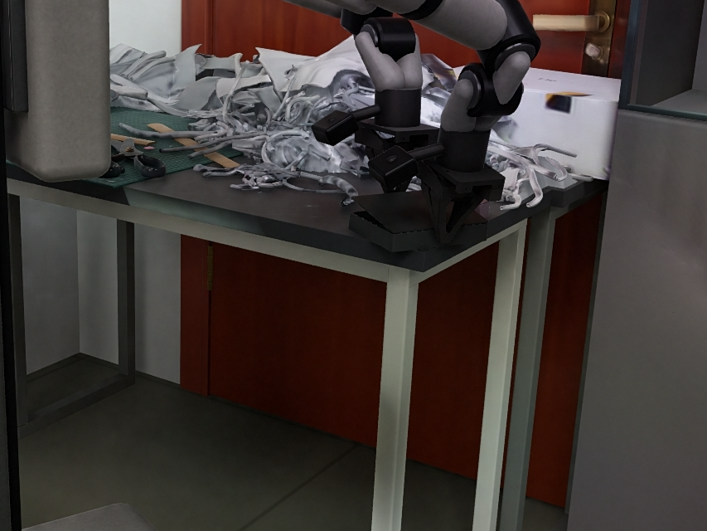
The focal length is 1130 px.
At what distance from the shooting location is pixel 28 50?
4.095ft

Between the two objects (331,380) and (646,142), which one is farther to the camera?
(331,380)

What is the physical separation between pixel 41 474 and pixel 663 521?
1.226 metres

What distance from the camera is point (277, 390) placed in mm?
2553

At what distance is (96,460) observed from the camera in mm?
2346

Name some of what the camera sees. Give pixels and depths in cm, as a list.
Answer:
- curved grey strip (182, 134): 180.9 cm
- black case (389, 215): 133.6 cm

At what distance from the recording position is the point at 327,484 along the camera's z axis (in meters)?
2.296

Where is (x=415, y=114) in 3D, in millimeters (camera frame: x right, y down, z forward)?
(75, -182, 1368)

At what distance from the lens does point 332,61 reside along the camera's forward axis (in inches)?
71.65

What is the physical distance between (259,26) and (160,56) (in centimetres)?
26.0

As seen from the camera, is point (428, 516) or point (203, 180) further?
point (428, 516)

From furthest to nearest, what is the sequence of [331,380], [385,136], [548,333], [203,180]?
[331,380], [548,333], [385,136], [203,180]

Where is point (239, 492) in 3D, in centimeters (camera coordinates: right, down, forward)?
(-22.6, 44.9, 225.0)

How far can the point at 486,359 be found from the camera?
2.249 m

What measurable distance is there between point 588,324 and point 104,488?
992mm

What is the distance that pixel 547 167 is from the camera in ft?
5.422

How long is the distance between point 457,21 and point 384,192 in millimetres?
355

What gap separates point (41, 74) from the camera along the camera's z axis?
124.9 cm
